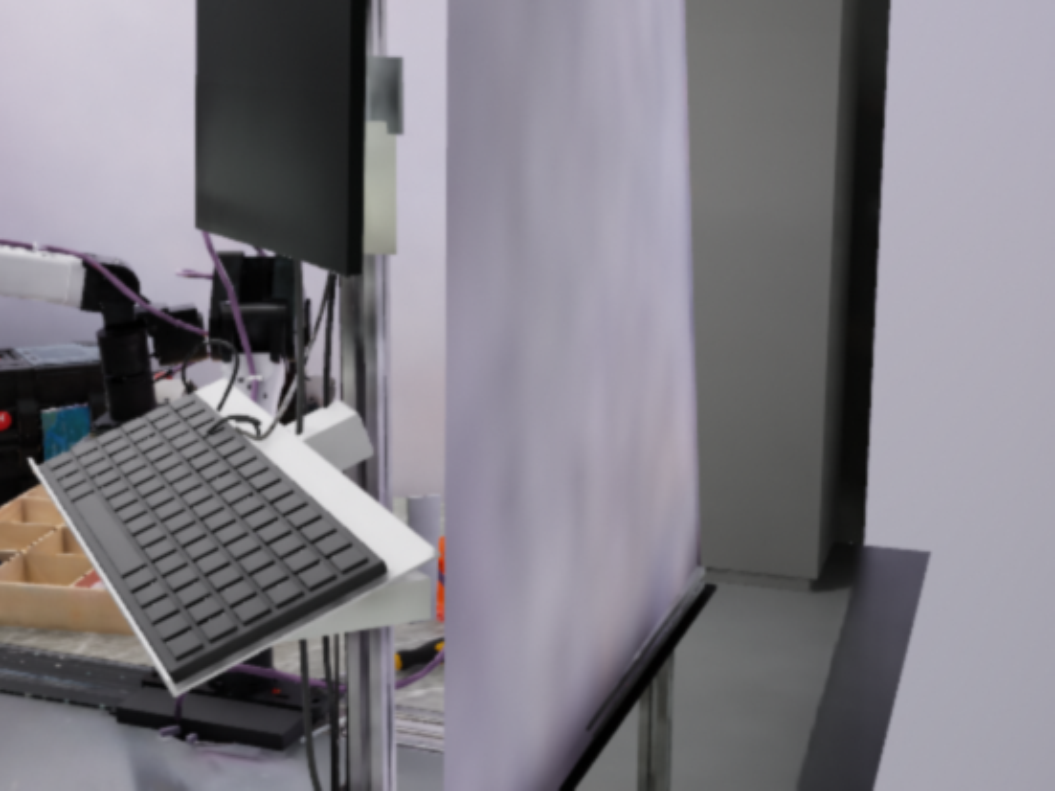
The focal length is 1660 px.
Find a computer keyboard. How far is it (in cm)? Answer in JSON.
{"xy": [202, 575], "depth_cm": 103.8}
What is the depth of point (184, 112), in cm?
244.1
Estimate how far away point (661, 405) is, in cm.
203.8
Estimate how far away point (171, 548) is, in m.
1.084
